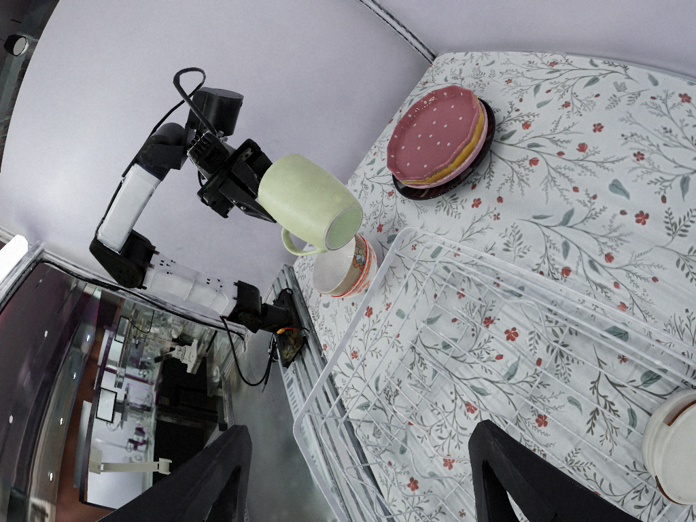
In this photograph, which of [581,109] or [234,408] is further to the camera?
[234,408]

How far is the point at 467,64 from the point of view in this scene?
1.727 feet

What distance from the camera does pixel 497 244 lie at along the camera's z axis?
1.175 ft

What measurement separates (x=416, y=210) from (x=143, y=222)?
0.68 metres

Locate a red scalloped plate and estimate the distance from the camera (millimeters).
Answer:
[446,135], 434 millimeters

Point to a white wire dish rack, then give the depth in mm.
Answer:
(319, 383), 354 mm

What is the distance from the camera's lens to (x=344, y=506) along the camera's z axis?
376mm

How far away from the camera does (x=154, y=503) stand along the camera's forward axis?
4.2 cm

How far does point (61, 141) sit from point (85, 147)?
0.08 metres

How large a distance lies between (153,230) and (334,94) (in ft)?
1.95

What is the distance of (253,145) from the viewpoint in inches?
13.89

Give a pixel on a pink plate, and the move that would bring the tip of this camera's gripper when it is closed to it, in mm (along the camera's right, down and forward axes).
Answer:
[452, 175], offset (147, -186, 322)

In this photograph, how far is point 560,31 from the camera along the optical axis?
1.023ft

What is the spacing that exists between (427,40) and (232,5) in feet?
1.62

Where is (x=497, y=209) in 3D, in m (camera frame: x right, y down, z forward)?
(0.204, -0.071, 0.375)

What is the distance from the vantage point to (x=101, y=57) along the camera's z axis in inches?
16.59

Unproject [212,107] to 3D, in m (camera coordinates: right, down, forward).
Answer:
(-0.182, -0.206, 0.341)

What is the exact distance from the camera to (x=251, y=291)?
0.62 metres

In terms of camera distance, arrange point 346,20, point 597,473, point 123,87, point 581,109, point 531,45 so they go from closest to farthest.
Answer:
point 597,473 < point 581,109 < point 531,45 < point 123,87 < point 346,20

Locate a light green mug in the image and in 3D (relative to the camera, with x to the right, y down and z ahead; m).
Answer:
(314, 213), at (-0.033, -0.046, 0.289)

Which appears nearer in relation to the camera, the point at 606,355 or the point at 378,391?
the point at 606,355
